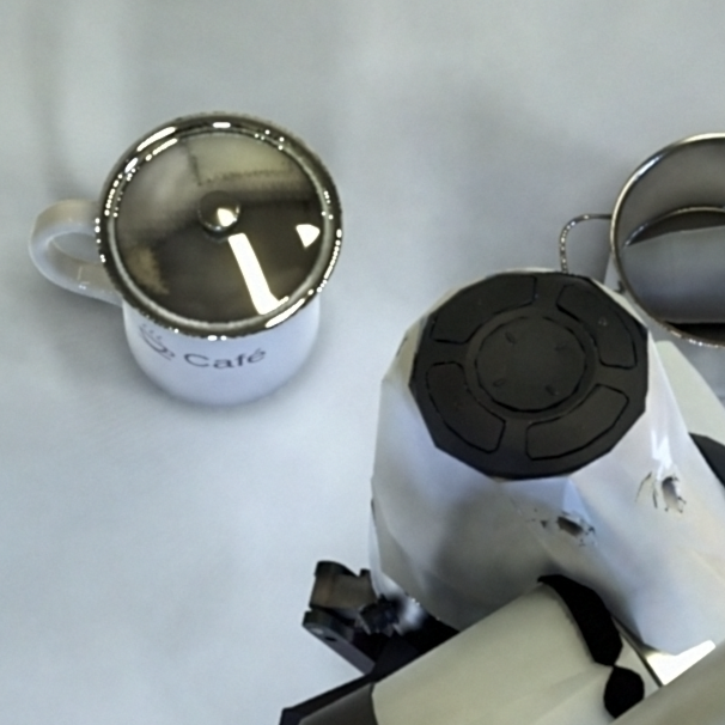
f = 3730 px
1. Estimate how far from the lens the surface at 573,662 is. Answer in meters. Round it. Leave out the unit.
1.1
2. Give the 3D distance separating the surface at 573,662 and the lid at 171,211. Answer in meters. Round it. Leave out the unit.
0.4
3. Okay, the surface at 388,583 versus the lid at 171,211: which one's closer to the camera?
surface at 388,583
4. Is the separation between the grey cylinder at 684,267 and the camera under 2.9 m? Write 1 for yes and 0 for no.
1
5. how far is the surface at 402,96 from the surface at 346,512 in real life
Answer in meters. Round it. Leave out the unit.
0.2
